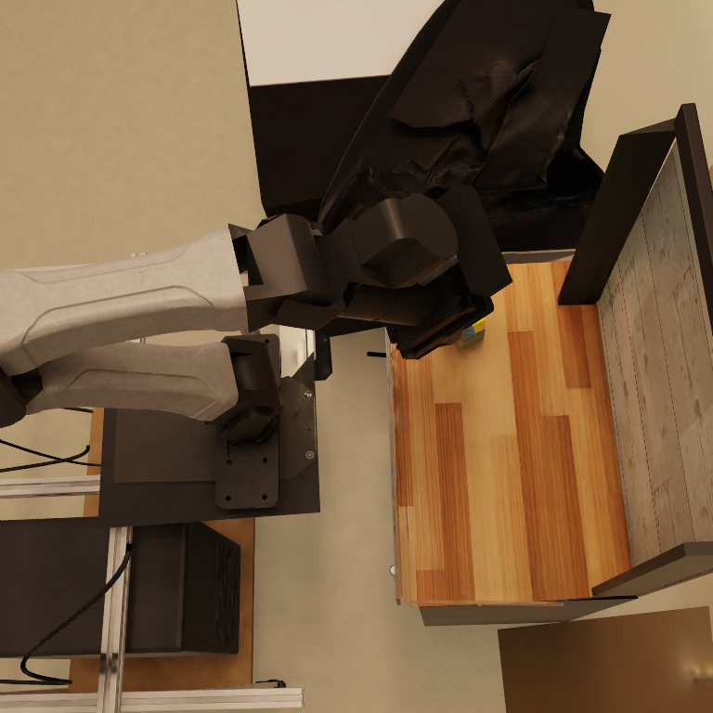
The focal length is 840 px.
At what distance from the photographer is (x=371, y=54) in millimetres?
1197

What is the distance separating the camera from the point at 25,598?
99.8 cm

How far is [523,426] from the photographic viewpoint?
37.32 inches

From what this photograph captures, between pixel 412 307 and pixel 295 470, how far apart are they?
30.4cm

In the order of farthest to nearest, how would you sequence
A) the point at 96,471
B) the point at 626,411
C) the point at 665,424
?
the point at 96,471 > the point at 626,411 > the point at 665,424

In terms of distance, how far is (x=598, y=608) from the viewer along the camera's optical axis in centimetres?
103.9

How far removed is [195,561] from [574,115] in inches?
29.66

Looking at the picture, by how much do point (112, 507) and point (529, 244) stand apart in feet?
2.392

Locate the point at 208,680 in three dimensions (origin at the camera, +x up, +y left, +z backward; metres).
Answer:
(-0.475, 0.217, -1.234)

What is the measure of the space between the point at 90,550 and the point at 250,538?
33.2 centimetres

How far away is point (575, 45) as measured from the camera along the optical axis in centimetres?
112.1

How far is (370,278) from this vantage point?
2.084 feet

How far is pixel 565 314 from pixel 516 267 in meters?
0.082

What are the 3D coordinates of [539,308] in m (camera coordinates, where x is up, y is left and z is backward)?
(0.057, -0.217, -0.995)

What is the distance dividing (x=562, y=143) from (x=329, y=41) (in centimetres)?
37.3

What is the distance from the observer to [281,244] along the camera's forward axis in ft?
2.046

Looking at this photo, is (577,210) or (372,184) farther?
(577,210)

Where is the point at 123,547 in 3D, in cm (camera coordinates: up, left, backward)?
(-21.4, 26.1, -94.1)

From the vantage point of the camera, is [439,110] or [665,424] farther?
[439,110]

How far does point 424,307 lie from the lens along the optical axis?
2.371 feet

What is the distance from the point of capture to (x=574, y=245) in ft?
4.399

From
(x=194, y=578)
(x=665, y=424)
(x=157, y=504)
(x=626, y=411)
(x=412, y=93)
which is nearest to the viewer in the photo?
(x=665, y=424)

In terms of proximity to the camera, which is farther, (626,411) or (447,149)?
(447,149)
